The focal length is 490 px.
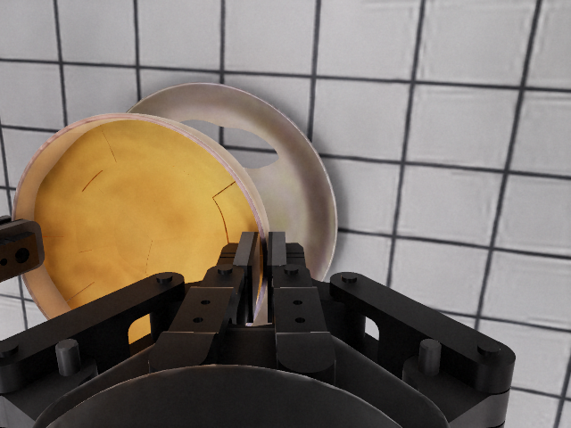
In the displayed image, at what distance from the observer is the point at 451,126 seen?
22.9 centimetres

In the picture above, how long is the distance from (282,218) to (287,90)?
0.067 metres

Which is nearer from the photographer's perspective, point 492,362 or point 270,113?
point 492,362

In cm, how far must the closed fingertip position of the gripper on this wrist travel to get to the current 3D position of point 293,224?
6.9

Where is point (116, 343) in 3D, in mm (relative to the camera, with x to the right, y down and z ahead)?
(-46, 35, 133)

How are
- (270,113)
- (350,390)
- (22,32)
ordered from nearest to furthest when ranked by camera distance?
(350,390) → (270,113) → (22,32)

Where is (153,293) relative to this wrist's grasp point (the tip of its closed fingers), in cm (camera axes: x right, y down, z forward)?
(-3.0, 0.5, -5.3)

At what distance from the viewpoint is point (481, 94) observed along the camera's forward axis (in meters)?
0.222

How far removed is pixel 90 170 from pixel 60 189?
0.017 m

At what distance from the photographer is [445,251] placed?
247 millimetres

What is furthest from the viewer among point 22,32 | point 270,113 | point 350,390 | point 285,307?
point 22,32

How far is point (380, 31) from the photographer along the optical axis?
0.225m

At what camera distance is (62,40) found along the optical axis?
0.266 metres

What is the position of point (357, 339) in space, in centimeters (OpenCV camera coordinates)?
(2.2, 3.9, 15.2)

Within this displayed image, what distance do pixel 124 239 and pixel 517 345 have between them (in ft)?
0.667

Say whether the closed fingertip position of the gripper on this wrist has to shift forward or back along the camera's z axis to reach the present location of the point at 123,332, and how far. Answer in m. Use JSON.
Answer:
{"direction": "back", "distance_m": 0.062}

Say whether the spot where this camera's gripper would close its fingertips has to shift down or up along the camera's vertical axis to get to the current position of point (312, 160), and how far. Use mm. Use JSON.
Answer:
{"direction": "up", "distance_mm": 45}

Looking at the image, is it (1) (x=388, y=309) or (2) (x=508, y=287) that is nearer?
(1) (x=388, y=309)

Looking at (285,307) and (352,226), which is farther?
(352,226)

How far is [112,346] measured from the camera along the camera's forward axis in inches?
5.20

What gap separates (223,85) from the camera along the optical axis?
0.239 m

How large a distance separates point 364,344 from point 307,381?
0.089 meters

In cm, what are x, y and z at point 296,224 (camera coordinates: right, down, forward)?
(0.6, 0.5, 26.2)

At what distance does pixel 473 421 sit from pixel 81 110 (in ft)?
0.823

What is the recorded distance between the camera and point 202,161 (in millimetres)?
204

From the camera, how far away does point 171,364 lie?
0.320 ft

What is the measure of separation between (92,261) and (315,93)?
0.134 meters
